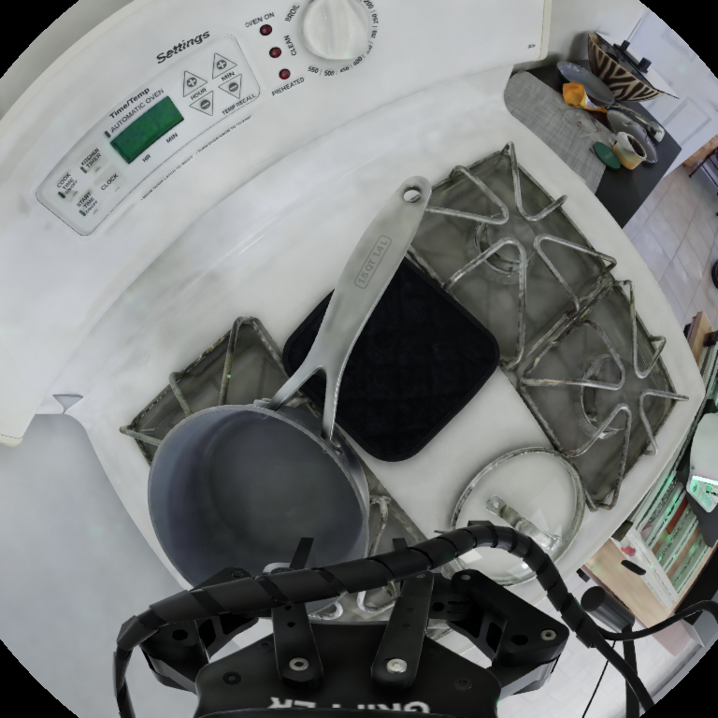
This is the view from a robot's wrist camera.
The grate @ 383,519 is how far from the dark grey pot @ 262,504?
11.3 centimetres
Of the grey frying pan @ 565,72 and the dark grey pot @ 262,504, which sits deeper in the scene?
the grey frying pan
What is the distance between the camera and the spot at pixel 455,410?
28.9 centimetres
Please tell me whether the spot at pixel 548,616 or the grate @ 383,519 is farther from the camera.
the grate @ 383,519
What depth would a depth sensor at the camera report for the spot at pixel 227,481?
26.5 centimetres
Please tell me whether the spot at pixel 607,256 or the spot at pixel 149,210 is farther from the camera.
the spot at pixel 607,256
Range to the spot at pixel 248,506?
26.1 centimetres
